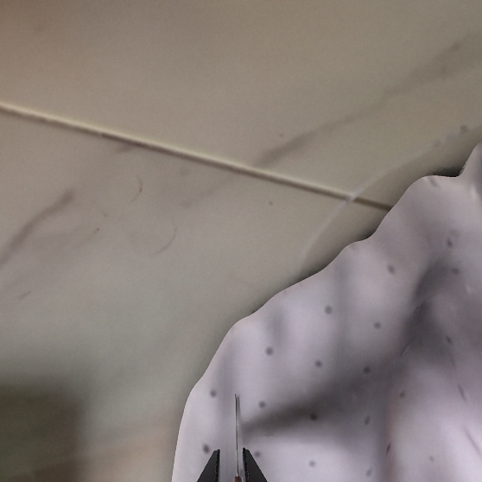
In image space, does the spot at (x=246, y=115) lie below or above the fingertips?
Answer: In the image, the spot at (x=246, y=115) is above the fingertips.
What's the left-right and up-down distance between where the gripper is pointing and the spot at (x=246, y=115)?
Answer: 7mm right and 142mm up to line up with the spot at (x=246, y=115).
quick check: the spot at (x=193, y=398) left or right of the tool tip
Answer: Left, as far as I can tell.
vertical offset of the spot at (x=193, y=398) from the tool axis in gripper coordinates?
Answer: In the end effector's frame, the vertical correction needed to align with the spot at (x=193, y=398) is 18mm up.
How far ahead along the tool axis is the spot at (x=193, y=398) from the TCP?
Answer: Looks like 7mm.
